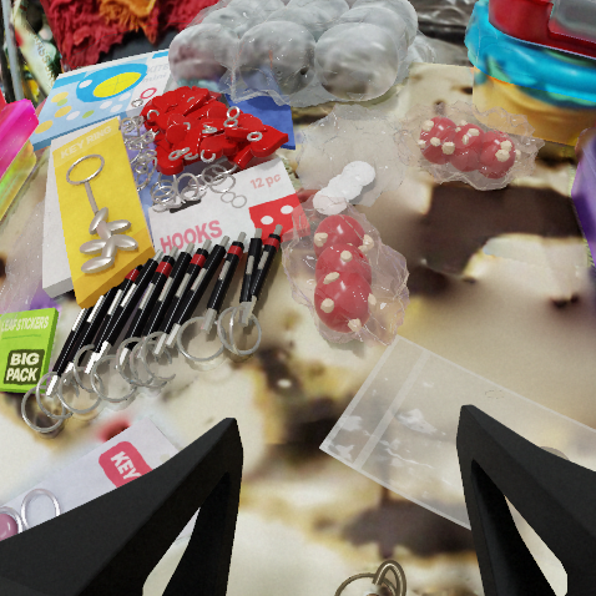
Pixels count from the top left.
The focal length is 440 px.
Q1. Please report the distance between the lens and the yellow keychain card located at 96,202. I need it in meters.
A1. 0.261 metres

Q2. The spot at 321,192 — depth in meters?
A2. 0.260 metres

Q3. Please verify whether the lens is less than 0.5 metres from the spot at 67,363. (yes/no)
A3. yes

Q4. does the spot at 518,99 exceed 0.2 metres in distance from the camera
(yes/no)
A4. yes

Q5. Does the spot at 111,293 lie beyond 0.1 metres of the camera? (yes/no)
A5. yes

